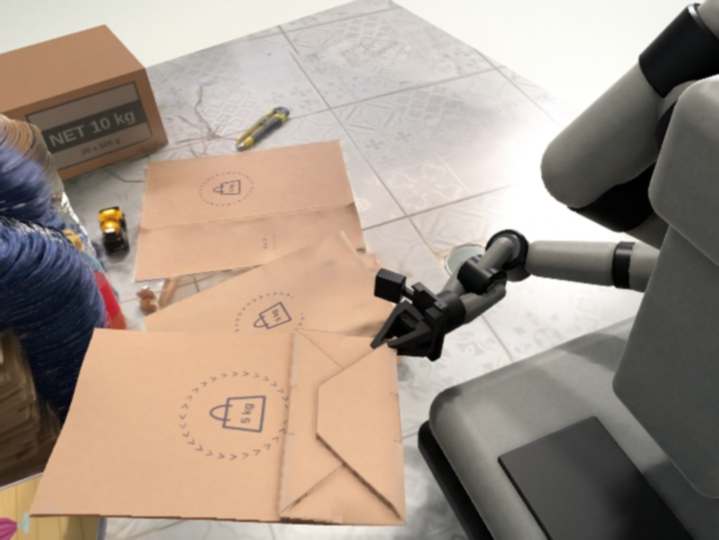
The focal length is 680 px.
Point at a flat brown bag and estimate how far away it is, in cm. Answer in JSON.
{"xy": [190, 205], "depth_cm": 157.9}
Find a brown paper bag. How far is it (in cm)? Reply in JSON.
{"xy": [275, 457], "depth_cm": 76.2}
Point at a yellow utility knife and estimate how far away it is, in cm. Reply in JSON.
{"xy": [274, 116], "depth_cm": 180.6}
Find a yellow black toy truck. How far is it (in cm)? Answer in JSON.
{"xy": [112, 236], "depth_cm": 144.5}
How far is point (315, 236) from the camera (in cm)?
148.1
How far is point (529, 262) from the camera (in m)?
0.958
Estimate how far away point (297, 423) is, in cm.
78.8
